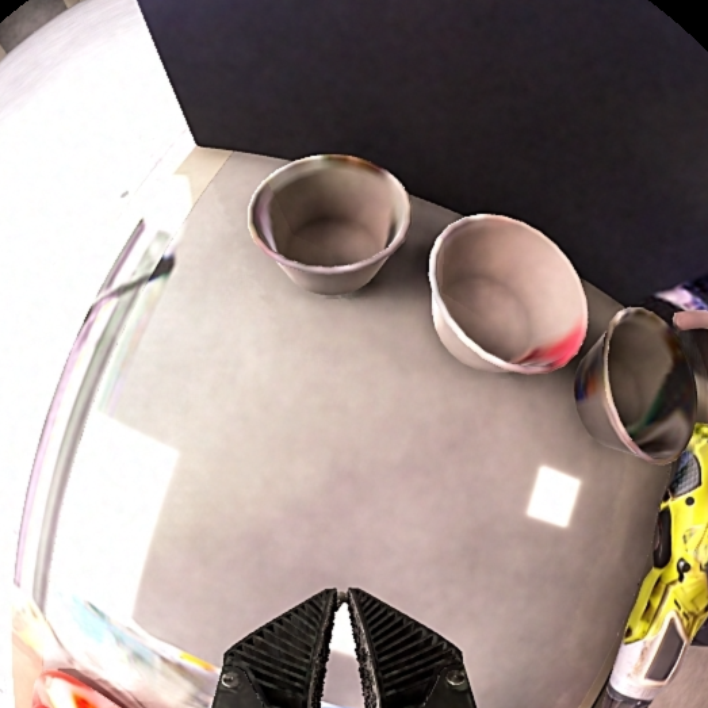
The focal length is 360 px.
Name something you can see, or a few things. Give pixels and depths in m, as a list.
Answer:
- curved cable [697, 317]: 0.134 m
- yellow power drill [682, 607]: 0.110 m
- small round tub [619, 401]: 0.195 m

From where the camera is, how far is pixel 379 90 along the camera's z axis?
0.529ft

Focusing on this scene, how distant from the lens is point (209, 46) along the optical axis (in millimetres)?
151

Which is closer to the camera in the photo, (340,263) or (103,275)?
(340,263)

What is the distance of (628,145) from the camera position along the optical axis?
0.120 m

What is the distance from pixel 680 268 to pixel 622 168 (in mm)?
80

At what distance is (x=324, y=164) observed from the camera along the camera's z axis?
0.188m

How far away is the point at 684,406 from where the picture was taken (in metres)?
0.159

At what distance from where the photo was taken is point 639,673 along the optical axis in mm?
102

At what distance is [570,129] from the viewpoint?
13.3 cm

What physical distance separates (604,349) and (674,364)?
7.9 cm

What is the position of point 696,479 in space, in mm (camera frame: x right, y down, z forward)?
(222, 65, 145)

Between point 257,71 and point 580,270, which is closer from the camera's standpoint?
point 257,71

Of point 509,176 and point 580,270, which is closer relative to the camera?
point 509,176

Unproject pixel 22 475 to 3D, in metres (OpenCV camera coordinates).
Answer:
(-1.461, 0.453, 1.025)

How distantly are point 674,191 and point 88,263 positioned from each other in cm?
188.8

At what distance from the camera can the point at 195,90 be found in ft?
0.615

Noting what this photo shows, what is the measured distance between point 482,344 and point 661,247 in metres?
0.135
